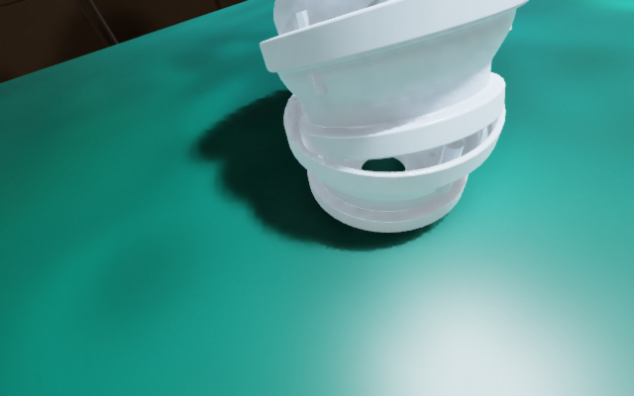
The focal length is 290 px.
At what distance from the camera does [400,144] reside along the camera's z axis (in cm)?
5.9

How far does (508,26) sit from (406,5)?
0.085 ft

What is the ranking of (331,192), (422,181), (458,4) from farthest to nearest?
(331,192) → (422,181) → (458,4)

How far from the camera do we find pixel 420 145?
5.9 cm

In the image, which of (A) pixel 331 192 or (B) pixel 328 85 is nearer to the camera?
(B) pixel 328 85

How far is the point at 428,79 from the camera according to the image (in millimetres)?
54

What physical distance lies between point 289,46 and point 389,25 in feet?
0.06

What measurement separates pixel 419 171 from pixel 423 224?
0.087 ft

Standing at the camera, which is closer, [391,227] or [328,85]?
[328,85]

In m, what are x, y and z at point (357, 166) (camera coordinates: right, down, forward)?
(0.014, -0.011, 0.101)

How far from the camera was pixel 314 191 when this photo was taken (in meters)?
0.09

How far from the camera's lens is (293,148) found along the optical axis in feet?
0.26

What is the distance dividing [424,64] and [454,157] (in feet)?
0.07

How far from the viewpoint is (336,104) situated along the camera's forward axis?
0.06 meters

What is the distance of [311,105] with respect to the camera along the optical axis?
6.9 cm

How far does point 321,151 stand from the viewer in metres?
0.07

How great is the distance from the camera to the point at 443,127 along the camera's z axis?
0.06 m

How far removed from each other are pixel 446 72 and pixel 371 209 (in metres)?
0.04

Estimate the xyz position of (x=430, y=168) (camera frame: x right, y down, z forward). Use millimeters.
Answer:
(25, -6, 63)

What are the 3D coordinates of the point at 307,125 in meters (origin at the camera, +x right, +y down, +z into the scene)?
(-0.002, -0.019, 0.076)

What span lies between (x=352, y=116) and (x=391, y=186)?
1.8cm

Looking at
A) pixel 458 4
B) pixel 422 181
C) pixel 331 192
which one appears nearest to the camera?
pixel 458 4
